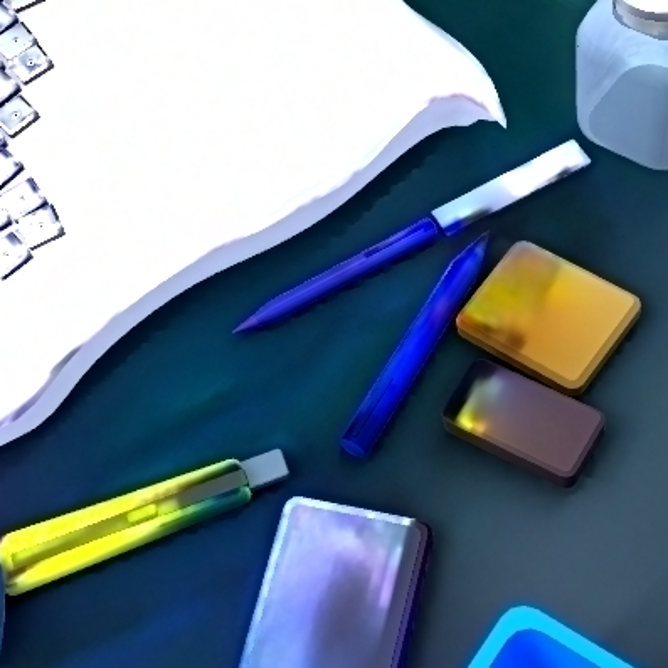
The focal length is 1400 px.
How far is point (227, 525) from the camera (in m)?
0.675
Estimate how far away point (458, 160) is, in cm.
74.7
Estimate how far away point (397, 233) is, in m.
0.734
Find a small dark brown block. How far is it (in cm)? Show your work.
Position in the image: (530, 433)
Endpoints: (456, 388), (592, 454)
Size in the image = √((592 − 456)² + (454 − 388)²) = 151 px
True size ≈ 6.8 cm
Distance = focal length × true size / size in the image = 1400 × 6.8 / 151 = 63.0 cm
